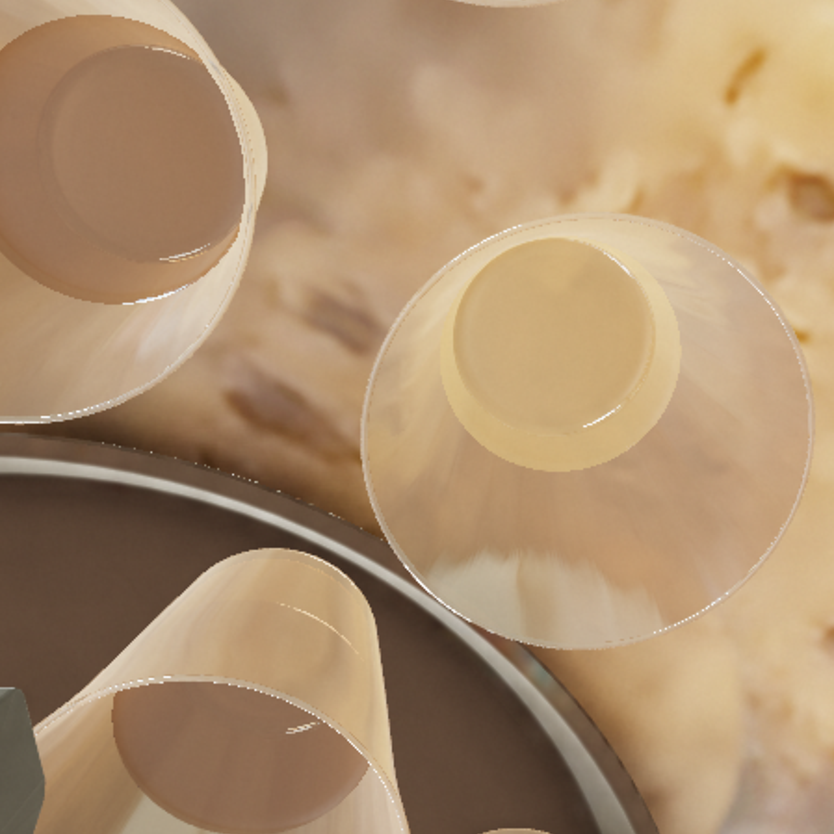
In the photo, the plain glass at column 649, row 439 is found to the right of the gripper.
Relative to the gripper, the point at column 801, row 10 is on the right.
The left/right gap between the gripper fingers and the point at column 586, row 99 measures thirteen millimetres right.
In the wrist camera frame, the gripper points at the point at column 801, row 10 by going up.
Pointing the TCP at the point at column 586, row 99 means moving it in the image up.
